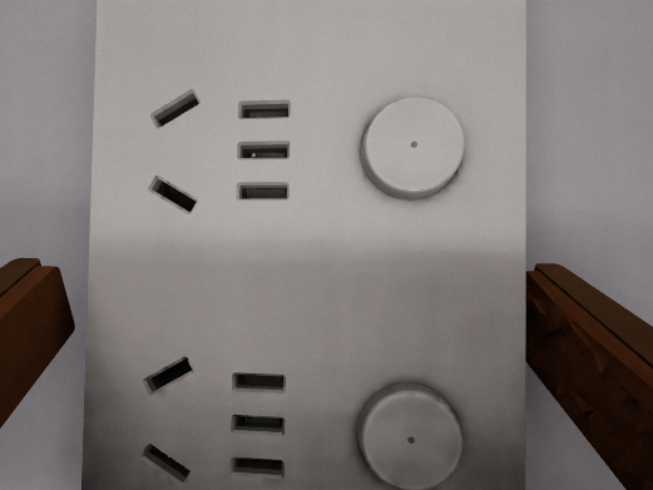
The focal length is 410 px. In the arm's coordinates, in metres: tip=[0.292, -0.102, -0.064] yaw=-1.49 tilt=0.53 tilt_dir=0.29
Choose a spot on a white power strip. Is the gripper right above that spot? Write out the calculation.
White power strip: at (252, 69)
Going straight down, the gripper lands at: (299, 295)
Gap right in the image ≈ -0.006 m
Gap up in the image ≈ 0.036 m
Image right, in the arm's axes = (cos(yaw), sin(yaw)) = (cos(-1.49), sin(-1.49)) = (0.081, -0.997)
Image up, in the arm's axes = (-sin(yaw), cos(yaw)) = (0.997, 0.081)
Move = gap right · image right + gap up · image up = -0.006 · (0.081, -0.997) + 0.036 · (0.997, 0.081) = (0.035, 0.009) m
Target = tip + move = (0.292, -0.102) + (0.035, 0.009) = (0.327, -0.093) m
Distance to move = √(0.035² + 0.009²) = 0.036 m
Lined up (within 0.02 m)? 0.036 ≥ 0.02, so no
